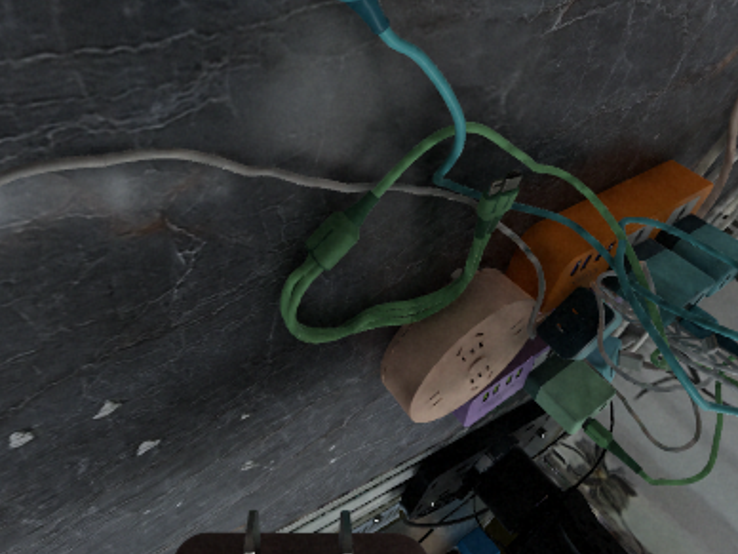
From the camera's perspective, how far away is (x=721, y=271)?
36.7 cm

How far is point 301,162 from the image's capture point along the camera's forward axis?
0.603 ft

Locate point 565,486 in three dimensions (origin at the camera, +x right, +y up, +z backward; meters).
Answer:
(0.288, -0.308, -0.903)

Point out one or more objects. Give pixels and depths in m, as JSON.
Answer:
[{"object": "power strip cord", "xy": [723, 179], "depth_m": 0.434}, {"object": "green charging cable", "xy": [339, 235], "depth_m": 0.203}, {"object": "pink round power strip", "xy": [468, 336], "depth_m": 0.303}]

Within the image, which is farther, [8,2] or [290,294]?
[290,294]

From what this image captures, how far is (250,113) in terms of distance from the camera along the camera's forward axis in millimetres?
157

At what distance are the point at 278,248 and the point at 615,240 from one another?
22.5cm

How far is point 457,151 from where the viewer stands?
197 mm

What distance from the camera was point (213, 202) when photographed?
0.562 feet

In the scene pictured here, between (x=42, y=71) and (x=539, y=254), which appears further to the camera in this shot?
(x=539, y=254)

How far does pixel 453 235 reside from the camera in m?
0.285

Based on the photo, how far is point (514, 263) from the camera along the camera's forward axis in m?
0.348

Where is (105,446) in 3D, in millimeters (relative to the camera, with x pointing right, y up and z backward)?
(-107, -68, -221)

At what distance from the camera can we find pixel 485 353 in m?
0.339

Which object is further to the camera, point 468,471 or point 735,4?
point 468,471

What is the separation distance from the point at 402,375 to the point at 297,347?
0.077 m

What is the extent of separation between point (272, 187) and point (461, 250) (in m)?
0.144

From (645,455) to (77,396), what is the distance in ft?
2.656
